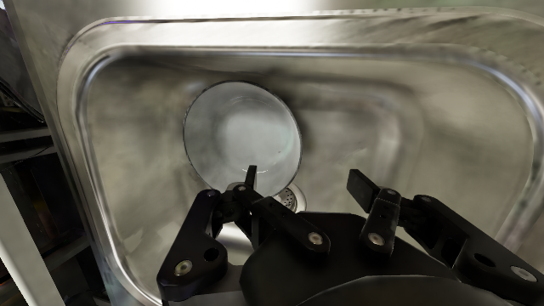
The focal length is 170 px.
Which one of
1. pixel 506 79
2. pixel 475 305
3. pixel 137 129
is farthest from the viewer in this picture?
pixel 137 129

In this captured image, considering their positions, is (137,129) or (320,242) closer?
(320,242)

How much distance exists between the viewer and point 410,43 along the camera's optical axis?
106mm

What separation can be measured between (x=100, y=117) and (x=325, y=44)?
0.255 m

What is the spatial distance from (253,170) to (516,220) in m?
0.199

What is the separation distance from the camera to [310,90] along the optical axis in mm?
253

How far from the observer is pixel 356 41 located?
11.2cm

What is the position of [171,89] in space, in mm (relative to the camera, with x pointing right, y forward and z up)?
(-159, 270, 100)

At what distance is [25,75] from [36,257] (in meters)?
0.459

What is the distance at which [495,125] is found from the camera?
5.25 inches

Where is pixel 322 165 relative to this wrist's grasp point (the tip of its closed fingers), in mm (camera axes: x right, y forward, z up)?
(60, 128, -3)

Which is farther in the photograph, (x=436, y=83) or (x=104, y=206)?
(x=104, y=206)

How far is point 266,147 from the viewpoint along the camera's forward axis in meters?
0.296

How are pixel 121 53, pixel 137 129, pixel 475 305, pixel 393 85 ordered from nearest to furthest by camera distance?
pixel 475 305 < pixel 121 53 < pixel 393 85 < pixel 137 129

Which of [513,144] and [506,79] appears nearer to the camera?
[506,79]

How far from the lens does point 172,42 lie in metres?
0.137

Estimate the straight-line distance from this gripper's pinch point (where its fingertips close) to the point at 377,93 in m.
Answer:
0.165

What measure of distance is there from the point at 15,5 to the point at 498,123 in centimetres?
42.9

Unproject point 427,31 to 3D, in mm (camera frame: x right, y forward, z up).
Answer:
(94, 103, 73)

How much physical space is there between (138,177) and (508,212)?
1.328ft

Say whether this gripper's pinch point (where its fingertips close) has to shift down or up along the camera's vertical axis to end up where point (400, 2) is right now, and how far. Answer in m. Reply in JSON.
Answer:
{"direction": "up", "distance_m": 0.109}

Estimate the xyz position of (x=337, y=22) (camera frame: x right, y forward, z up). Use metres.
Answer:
(0.042, 0.111, 0.085)

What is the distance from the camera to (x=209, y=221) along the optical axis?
0.085 m

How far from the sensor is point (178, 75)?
0.241 meters

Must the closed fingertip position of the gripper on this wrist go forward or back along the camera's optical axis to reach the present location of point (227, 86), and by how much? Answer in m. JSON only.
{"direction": "forward", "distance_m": 0.060}

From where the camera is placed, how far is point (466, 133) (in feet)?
0.529

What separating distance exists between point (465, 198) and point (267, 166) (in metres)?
0.241
